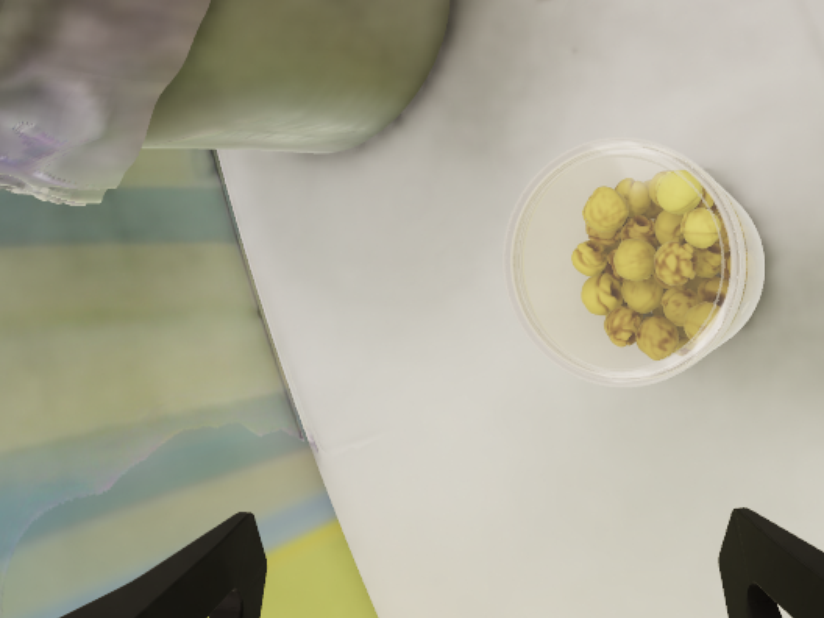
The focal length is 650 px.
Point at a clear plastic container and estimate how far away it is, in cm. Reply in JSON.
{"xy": [593, 286], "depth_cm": 24.8}
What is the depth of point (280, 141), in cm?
37.1
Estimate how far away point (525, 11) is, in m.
0.355
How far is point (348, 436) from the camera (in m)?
0.485
